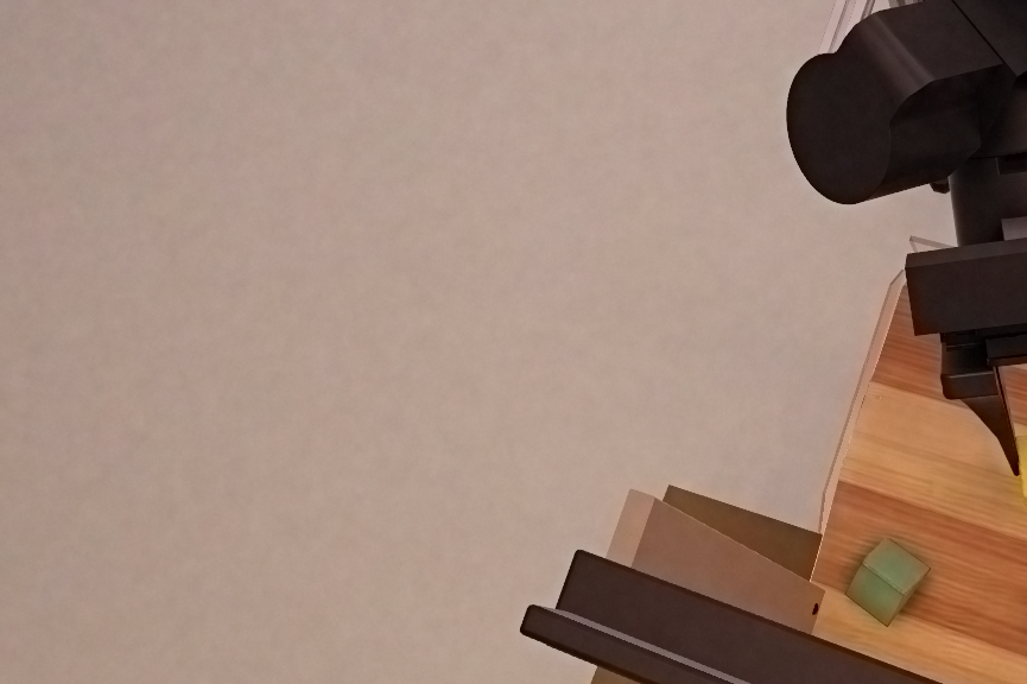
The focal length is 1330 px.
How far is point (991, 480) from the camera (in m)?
0.732
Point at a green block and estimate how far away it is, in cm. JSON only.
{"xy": [896, 569], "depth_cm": 72.3}
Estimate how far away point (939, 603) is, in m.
0.723
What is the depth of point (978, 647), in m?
0.710
